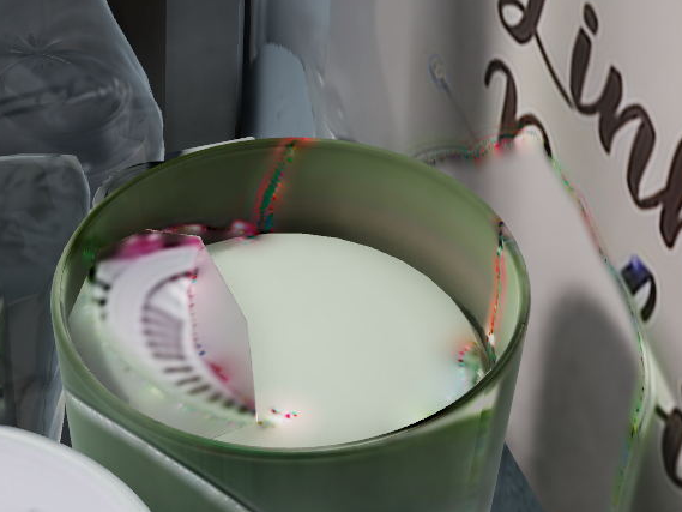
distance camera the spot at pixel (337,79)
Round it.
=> 0.57 m
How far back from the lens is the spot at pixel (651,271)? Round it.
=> 0.42 m
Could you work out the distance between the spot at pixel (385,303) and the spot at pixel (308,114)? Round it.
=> 0.18 m
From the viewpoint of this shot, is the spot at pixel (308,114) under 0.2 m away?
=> No
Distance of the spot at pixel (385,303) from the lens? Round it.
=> 0.43 m
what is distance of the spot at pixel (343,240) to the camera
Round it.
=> 0.45 m
